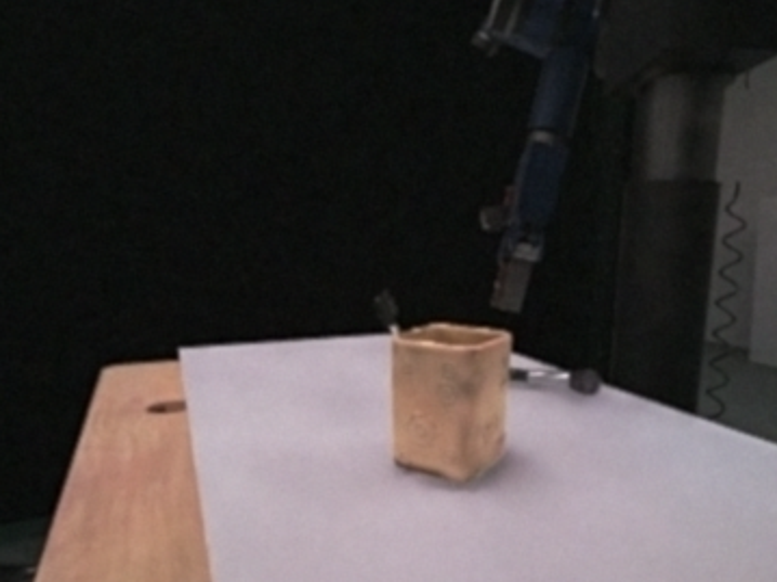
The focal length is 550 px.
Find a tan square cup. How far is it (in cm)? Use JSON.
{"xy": [472, 392], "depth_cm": 40.7}
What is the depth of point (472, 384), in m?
0.406
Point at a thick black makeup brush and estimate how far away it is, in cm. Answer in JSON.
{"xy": [587, 388], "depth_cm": 67.2}
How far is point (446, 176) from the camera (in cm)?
203.9
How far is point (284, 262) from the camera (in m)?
1.844
